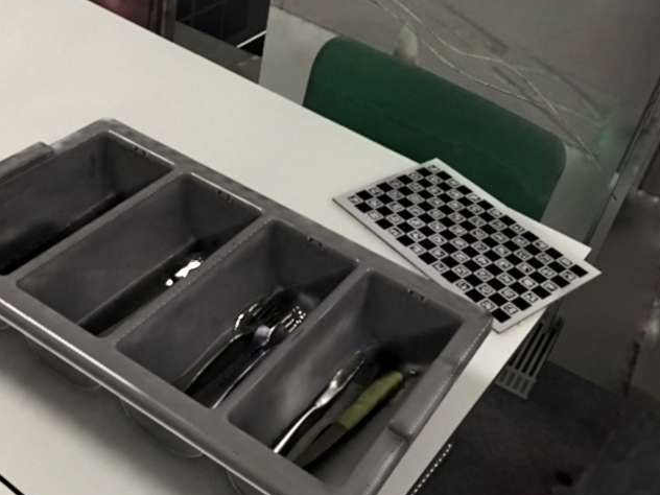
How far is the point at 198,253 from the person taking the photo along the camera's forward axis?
0.99 metres

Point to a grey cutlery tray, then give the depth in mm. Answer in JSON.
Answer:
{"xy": [97, 186], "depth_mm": 1046}

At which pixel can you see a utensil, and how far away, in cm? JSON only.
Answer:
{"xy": [373, 398], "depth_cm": 88.0}

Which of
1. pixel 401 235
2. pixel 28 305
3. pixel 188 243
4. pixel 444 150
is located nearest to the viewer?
pixel 28 305

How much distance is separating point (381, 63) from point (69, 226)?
677mm

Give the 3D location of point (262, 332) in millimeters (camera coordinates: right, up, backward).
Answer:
(-73, -92, -928)

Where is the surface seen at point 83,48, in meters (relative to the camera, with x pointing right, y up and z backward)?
(-0.401, 0.323, -1.371)

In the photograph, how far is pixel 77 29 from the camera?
1418 mm

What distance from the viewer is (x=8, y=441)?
776 millimetres

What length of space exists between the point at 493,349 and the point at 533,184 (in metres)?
0.46

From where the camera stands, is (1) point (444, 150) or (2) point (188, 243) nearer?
(2) point (188, 243)

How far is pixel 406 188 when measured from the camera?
120.8cm

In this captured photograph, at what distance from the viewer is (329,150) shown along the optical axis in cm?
126.1

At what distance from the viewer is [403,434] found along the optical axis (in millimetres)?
734

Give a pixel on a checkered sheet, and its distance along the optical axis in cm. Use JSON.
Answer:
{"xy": [503, 243], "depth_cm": 114.7}

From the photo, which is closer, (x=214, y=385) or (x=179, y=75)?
(x=214, y=385)

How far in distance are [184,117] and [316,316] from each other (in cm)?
54.2

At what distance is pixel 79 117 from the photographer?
3.978 feet

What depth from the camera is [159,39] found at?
1443 mm

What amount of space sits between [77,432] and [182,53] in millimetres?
793
